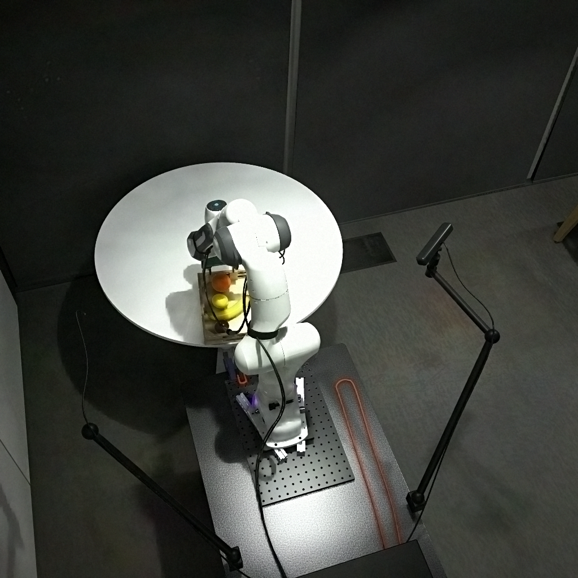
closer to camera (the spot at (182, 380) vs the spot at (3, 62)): spot at (3, 62)
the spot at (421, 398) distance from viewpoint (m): 3.12
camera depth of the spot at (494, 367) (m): 3.24
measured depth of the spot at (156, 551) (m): 2.63
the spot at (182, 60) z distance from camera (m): 2.71
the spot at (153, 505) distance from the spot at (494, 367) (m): 1.73
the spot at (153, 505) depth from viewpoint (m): 2.74
